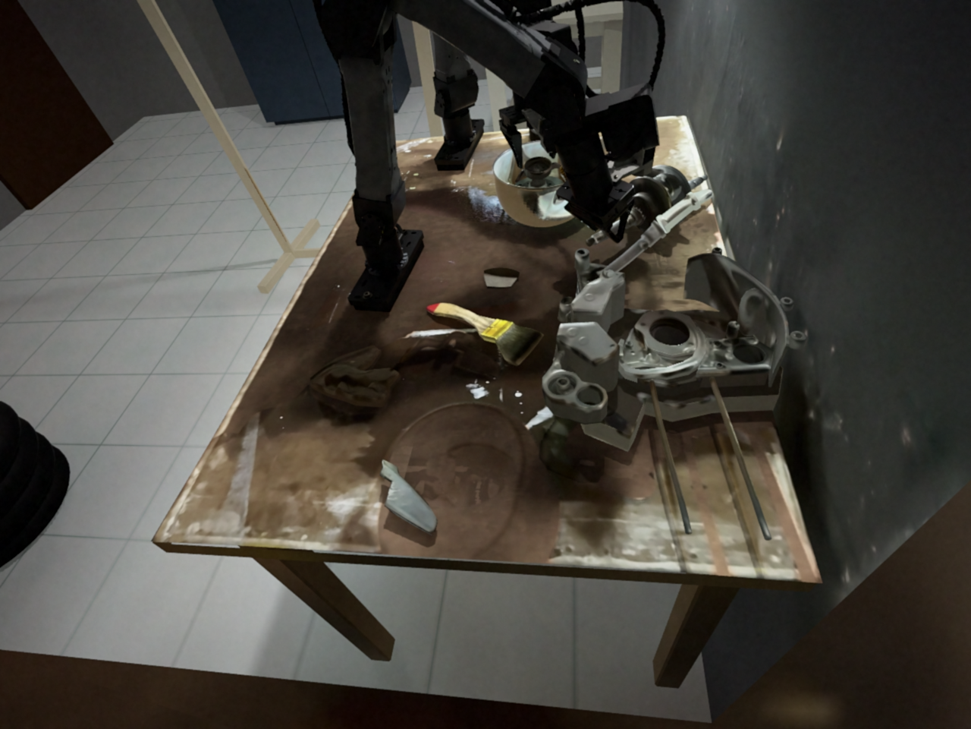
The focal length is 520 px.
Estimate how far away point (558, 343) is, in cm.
63.4
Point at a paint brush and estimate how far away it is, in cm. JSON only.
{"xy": [510, 343], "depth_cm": 74.1}
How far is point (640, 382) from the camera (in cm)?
62.0
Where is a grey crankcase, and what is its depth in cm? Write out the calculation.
Position in the image: (636, 369)
Edges: (556, 336), (781, 376)
Size in the image = sqrt((781 - 556)**2 + (376 - 336)**2) = 229 px
Real size ~ 25.9 cm
Distance = focal length * real size / size in the image = 520 * 25.9 / 229 = 58.8 cm
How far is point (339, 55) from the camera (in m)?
0.624
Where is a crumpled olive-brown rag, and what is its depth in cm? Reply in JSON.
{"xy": [334, 379], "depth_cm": 73.2}
